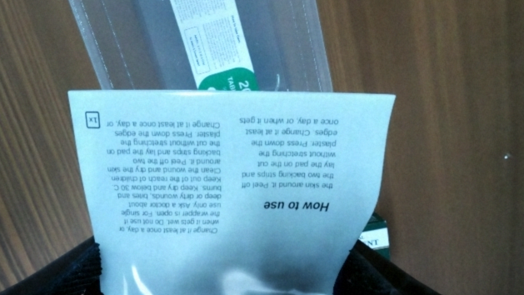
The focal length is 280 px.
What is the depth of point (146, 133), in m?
0.07
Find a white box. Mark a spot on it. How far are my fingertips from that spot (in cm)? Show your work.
Where the fingertips would meet: pixel (228, 244), depth ~ 9.7 cm
White box: pixel (211, 11), depth ~ 22.6 cm
Ahead = object depth - fingertip depth = 22.6 - 9.7 = 12.9 cm
Right of the fingertips ~ -2.0 cm
Down from the fingertips ~ -14.7 cm
Straight-line distance = sqrt(ahead**2 + right**2 + down**2) = sqrt(12.9**2 + (-2.0)**2 + (-14.7)**2) = 19.7 cm
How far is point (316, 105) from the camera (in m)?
0.07
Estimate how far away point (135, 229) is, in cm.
7.4
